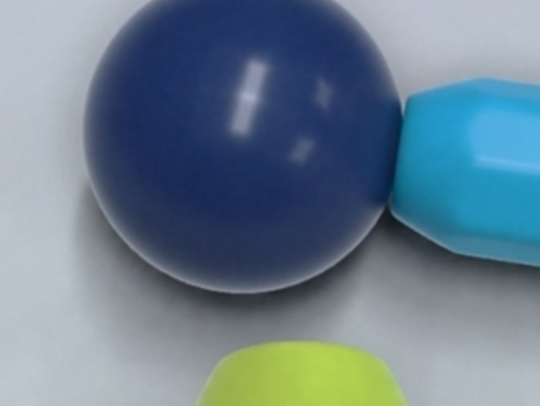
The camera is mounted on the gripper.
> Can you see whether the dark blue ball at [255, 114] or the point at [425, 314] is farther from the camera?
My answer is the point at [425, 314].
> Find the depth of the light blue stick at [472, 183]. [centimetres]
The depth is 17.3 cm.
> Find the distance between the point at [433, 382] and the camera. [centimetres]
About 19.0 cm.
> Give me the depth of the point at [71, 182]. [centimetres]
20.1 cm.
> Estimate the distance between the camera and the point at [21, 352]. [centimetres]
That's 19.3 cm.
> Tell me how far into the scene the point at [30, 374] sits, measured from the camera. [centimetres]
Roughly 19.1 cm from the viewpoint.
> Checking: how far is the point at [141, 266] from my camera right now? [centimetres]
Roughly 19.7 cm from the viewpoint.
